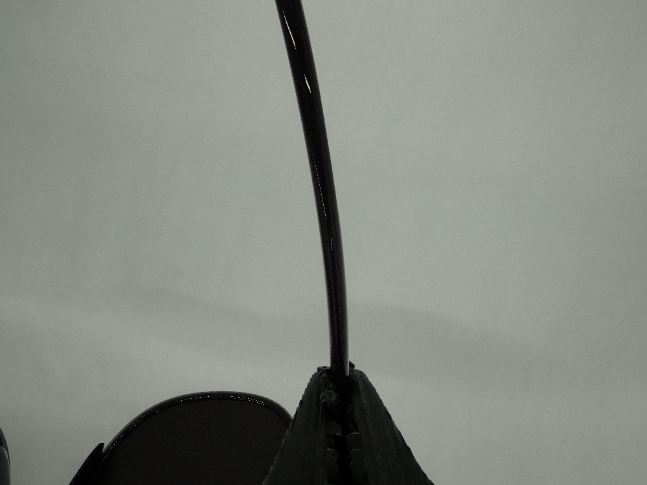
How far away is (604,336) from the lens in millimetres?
196

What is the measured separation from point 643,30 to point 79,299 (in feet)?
0.755

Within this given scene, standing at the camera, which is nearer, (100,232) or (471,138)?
(471,138)

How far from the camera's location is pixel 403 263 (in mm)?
212

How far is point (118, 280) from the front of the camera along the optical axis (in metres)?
0.240

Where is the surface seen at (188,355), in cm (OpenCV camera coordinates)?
(-5.3, 4.4, 23.3)

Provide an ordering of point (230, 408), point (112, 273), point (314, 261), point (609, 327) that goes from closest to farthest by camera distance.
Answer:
point (230, 408)
point (609, 327)
point (314, 261)
point (112, 273)

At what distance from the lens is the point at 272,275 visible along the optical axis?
0.224m

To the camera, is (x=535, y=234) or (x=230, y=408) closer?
(x=230, y=408)

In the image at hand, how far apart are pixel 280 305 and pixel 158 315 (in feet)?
0.169

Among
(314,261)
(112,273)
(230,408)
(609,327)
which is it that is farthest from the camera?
(112,273)

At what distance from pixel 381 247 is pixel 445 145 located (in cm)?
4.2

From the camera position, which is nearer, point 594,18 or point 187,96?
point 594,18

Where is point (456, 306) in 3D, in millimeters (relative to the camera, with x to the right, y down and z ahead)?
(47, 22, 207)

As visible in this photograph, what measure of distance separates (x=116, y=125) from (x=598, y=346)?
0.649 feet

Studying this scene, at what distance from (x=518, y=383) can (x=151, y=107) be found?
17.3cm

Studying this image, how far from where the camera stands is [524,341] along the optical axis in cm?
20.2

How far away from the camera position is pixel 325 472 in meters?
0.073

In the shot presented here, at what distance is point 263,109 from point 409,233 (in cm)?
7.3

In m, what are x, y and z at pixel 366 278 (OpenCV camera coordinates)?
(0.016, 0.013, 0.215)

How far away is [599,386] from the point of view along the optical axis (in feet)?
0.644

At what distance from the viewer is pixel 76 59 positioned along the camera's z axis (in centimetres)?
24.4

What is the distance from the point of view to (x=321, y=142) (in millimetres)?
73
